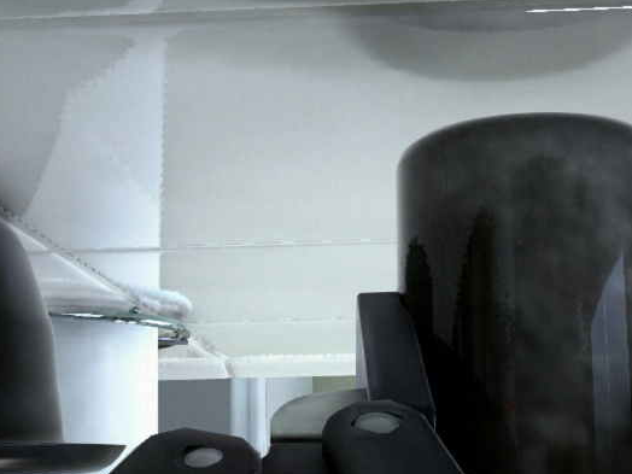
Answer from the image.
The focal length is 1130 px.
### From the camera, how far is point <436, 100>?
18.3 centimetres

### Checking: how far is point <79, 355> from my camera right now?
40.0 centimetres

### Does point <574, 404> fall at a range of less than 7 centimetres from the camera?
No

